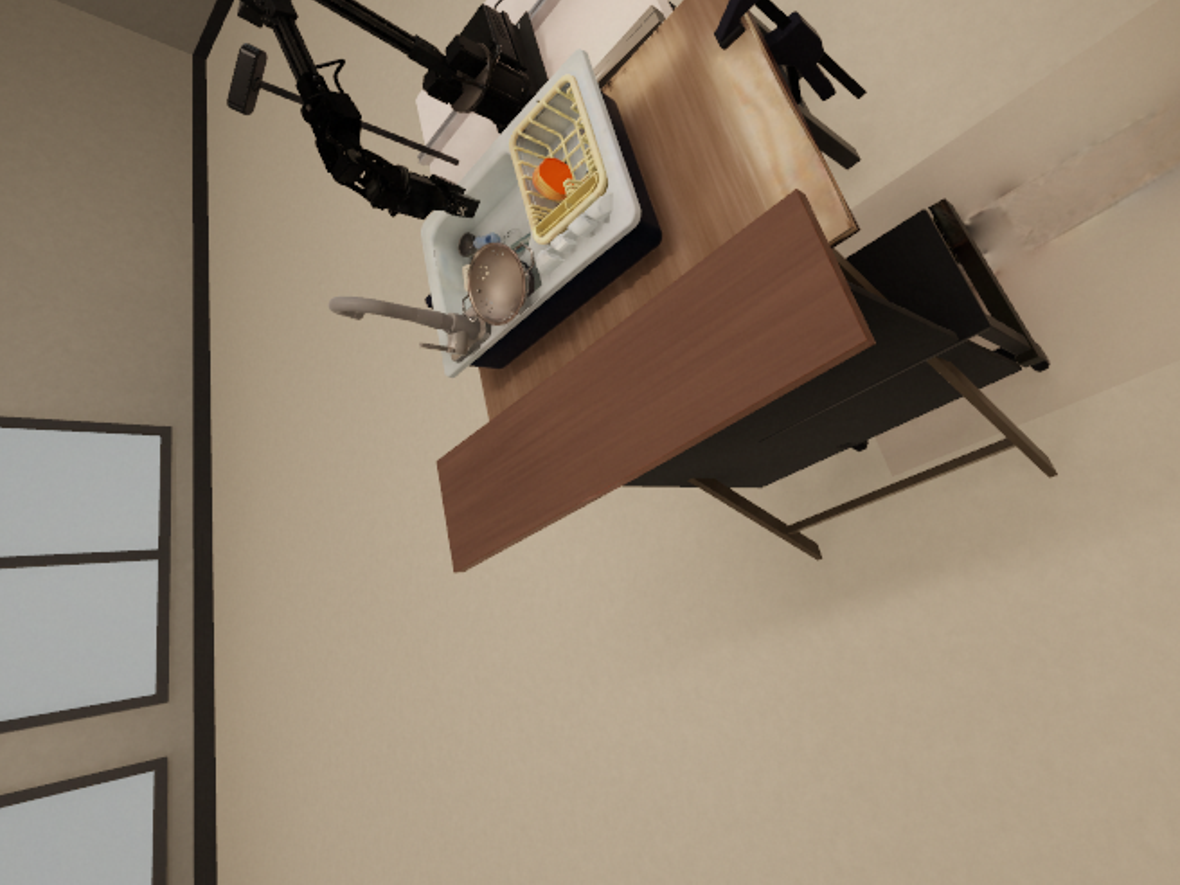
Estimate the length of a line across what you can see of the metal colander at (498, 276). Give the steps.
Real span: about 10.1 cm
Endpoints: (498, 243), (498, 325)
Apparent span = 325 - 243 = 82 px
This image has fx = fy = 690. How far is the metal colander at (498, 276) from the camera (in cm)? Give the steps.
Distance from the camera = focal length * real span / apparent span = 690 * 10.1 / 82 = 85.0 cm
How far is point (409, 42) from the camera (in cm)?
94.8
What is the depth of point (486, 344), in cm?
90.7
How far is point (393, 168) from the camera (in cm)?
80.3
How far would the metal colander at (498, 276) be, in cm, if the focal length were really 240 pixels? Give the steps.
Distance from the camera = focal length * real span / apparent span = 240 * 10.1 / 82 = 29.6 cm
